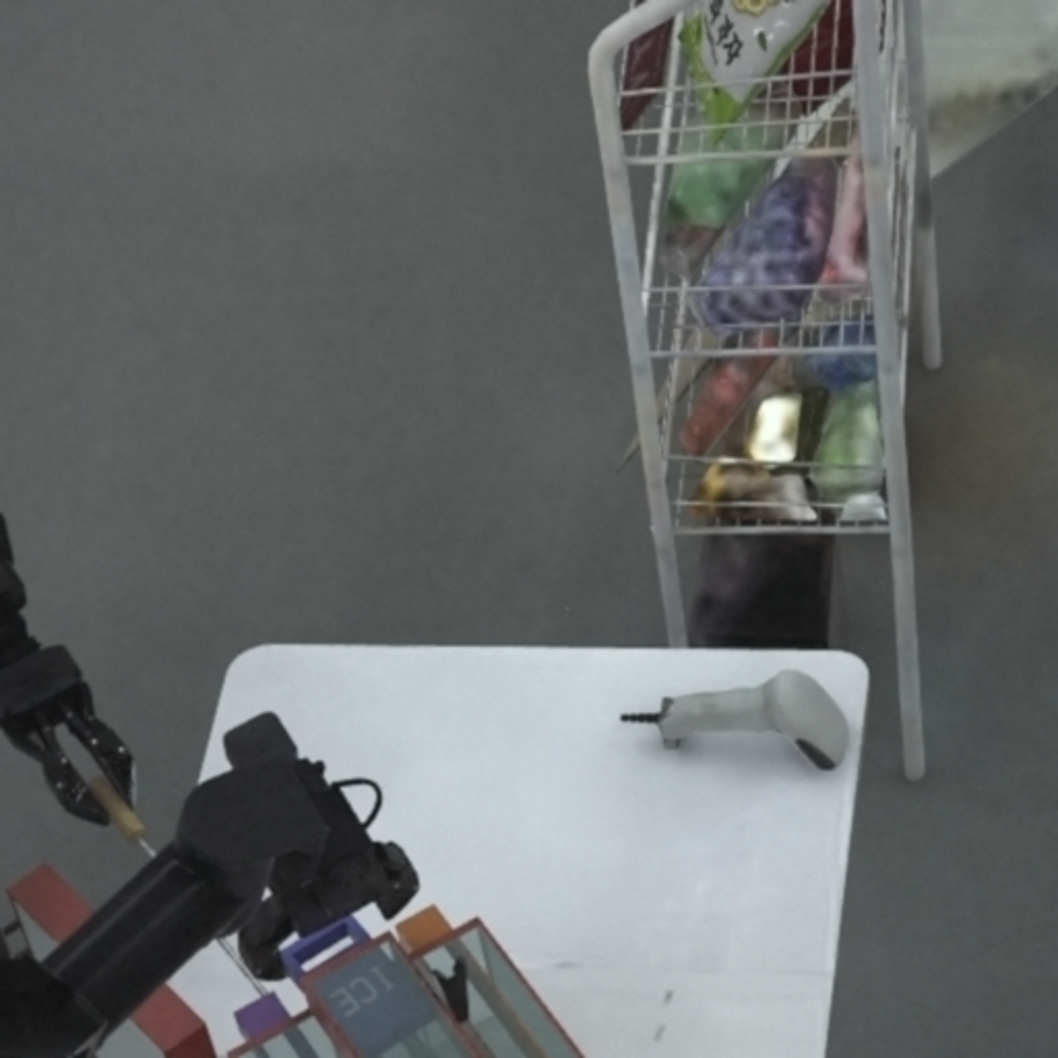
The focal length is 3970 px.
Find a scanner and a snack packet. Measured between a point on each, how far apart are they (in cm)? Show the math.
Scanner: at (763, 711), depth ≈ 351.5 cm
Snack packet: at (742, 476), depth ≈ 421.8 cm
Gap across the image ≈ 21.9 cm
Depth gap = 421.8 - 351.5 = 70.3 cm
Total distance = √(gap across the image² + depth gap²) = √(21.9² + 70.3²) = 73.6 cm
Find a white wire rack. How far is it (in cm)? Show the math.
Pixel: (608, 114)
Edges: (634, 398), (904, 383)
Apparent size = √((904 - 634)² + (398 - 383)²) = 270 px
Physical size ≈ 27.8 cm
Distance from the camera = focal length · physical size / apparent size = 3970 · 27.8 / 270 = 408.8 cm
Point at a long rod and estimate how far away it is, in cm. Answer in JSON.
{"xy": [127, 827], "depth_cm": 345.0}
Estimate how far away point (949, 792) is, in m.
4.46
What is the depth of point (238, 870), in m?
2.93
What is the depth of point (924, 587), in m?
4.68
